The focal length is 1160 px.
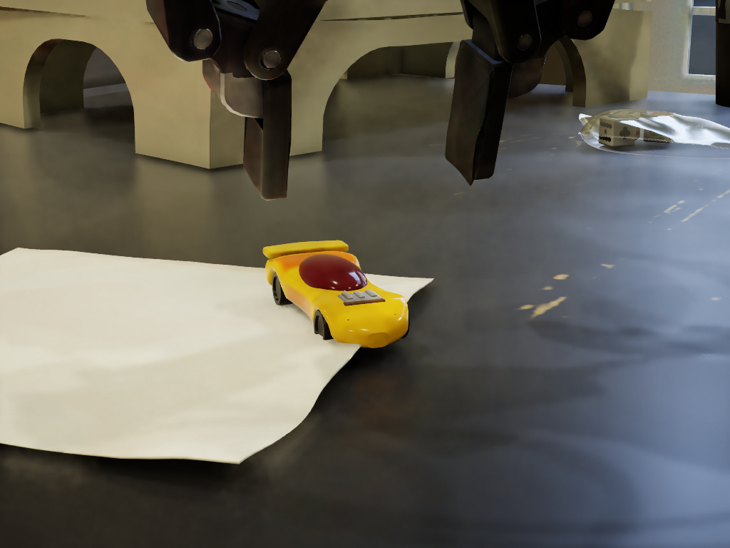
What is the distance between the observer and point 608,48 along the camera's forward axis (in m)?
0.85

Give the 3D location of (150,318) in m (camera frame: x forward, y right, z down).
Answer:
(0.367, -0.068, 0.014)

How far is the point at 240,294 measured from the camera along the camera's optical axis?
1.283 ft

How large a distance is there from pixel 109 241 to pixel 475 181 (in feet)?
0.65

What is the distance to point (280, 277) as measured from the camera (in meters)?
0.37

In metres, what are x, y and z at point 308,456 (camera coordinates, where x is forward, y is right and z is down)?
(0.272, -0.013, 0.043)

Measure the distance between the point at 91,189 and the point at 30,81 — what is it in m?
0.21

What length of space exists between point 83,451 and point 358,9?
0.45 meters

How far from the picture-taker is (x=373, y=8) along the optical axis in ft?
2.21

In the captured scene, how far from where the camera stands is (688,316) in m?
0.37

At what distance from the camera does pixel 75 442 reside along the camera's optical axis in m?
0.27

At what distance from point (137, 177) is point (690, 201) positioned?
0.903 ft

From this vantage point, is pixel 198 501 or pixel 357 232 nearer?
pixel 198 501

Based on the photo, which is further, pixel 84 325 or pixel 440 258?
pixel 440 258

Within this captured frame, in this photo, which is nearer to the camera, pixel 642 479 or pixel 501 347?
pixel 642 479

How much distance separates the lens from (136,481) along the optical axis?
260 mm

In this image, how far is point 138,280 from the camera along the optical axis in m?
0.41
